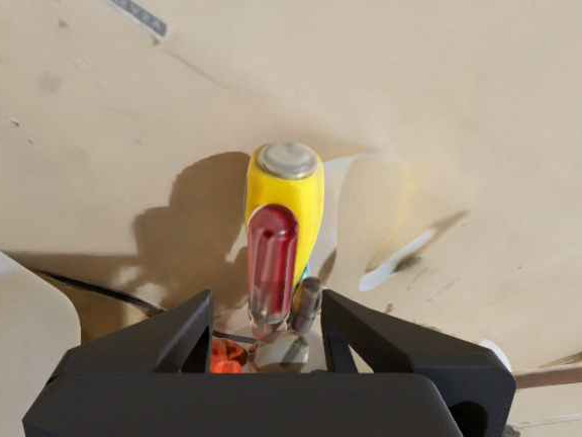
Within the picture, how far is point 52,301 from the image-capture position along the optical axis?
0.672ft

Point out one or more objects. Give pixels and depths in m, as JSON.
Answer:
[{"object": "red handled screwdriver", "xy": [271, 235], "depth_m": 0.152}, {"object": "grey-brown screwdriver", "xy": [311, 286], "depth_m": 0.212}]

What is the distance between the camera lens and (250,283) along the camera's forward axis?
18.4cm

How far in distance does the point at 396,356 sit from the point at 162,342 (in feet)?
0.155

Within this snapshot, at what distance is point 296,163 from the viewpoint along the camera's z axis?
0.564 feet

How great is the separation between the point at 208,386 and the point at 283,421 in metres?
0.014

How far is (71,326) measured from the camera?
0.698 feet

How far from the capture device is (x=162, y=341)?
86mm

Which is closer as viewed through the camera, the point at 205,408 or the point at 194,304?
the point at 205,408

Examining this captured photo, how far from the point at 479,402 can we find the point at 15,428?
7.52 inches

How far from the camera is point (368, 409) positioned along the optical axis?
70 mm

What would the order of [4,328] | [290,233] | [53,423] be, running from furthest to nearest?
[4,328], [290,233], [53,423]

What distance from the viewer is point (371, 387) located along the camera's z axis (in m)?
0.074

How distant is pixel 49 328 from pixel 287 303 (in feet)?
0.377

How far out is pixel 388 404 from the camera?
7.1 cm

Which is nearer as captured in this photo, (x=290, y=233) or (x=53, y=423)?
(x=53, y=423)

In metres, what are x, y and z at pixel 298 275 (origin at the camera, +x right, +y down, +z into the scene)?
(0.003, 0.028, 0.208)

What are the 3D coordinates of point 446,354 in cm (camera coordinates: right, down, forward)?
(2.9, 2.6, 8.3)
